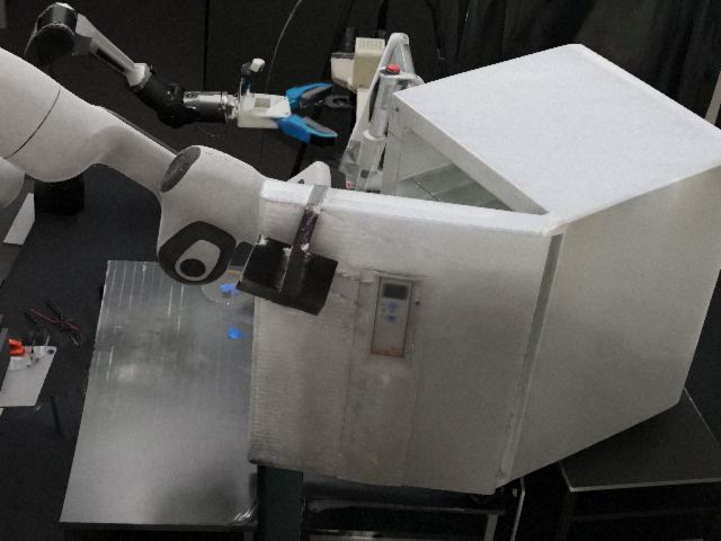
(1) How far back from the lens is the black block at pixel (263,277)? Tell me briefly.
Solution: Approximately 146 cm.
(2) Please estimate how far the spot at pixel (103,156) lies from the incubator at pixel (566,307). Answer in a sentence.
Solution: They're about 60 cm apart.
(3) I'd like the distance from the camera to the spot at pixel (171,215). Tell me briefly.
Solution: 160 cm or so.
